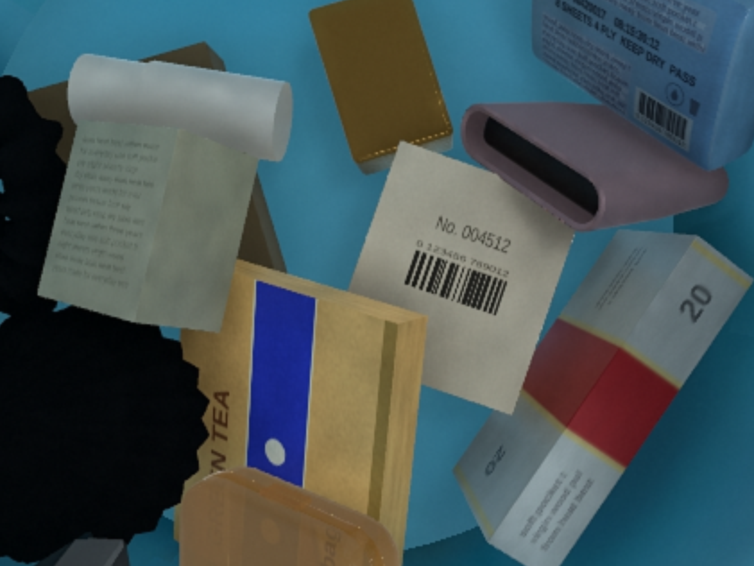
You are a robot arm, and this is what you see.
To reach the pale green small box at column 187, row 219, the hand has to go left.
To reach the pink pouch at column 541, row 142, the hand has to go right.
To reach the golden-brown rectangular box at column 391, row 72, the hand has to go left.
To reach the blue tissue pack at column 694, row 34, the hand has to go right.
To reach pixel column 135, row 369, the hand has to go left.
